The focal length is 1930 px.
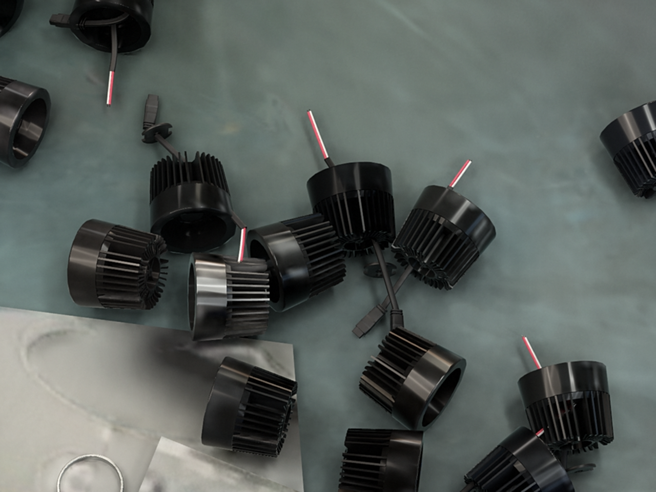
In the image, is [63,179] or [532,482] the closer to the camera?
[532,482]

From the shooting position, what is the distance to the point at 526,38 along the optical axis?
145.8 centimetres

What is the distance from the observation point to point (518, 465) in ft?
4.094

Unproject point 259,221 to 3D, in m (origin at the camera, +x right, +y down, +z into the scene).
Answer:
(-0.049, -0.018, 1.376)

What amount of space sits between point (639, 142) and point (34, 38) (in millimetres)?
451

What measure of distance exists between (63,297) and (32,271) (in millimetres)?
30

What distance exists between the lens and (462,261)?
1.325 meters

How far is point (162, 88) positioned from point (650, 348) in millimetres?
401

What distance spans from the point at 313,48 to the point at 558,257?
0.800 ft

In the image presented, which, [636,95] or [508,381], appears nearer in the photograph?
[508,381]

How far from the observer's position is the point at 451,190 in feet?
4.361

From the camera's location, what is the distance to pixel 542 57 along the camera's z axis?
1.452 m

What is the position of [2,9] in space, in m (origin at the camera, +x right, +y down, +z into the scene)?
(-0.241, -0.175, 1.426)

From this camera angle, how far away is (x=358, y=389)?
1.324 m

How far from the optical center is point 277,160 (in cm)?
139.9

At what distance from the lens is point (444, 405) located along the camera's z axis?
1313 mm

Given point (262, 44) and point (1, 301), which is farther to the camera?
point (262, 44)
